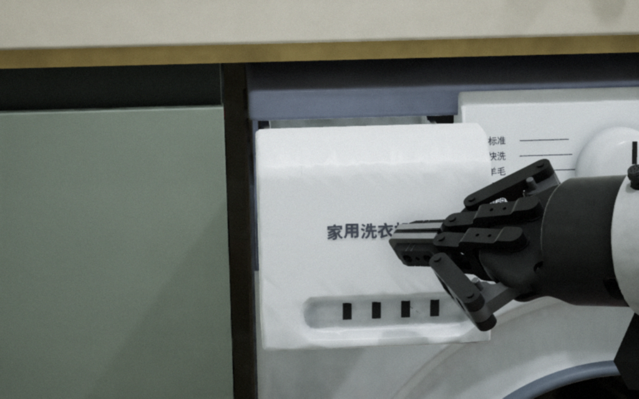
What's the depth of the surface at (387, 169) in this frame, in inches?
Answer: about 34.5 in
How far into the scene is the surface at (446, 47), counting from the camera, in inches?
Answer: about 39.1 in
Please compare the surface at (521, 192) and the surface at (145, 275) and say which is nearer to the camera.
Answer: the surface at (521, 192)
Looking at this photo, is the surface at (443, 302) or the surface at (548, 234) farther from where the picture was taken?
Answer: the surface at (443, 302)
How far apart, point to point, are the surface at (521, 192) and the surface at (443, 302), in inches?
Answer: about 4.6 in
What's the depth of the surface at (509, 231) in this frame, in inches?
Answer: about 30.6 in
